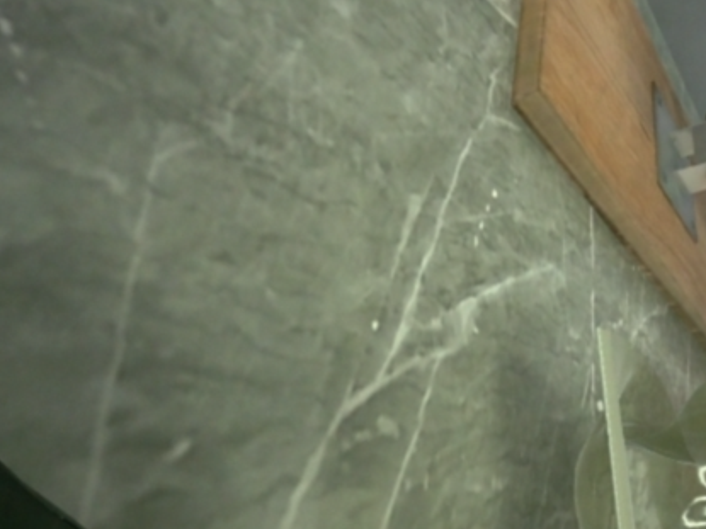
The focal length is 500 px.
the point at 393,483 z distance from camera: 13.7 centimeters
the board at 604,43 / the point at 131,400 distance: 33.6 centimeters
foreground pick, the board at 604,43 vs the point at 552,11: The point at 552,11
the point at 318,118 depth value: 14.6 centimeters
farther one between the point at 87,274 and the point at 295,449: The point at 295,449
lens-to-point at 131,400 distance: 9.8 centimeters
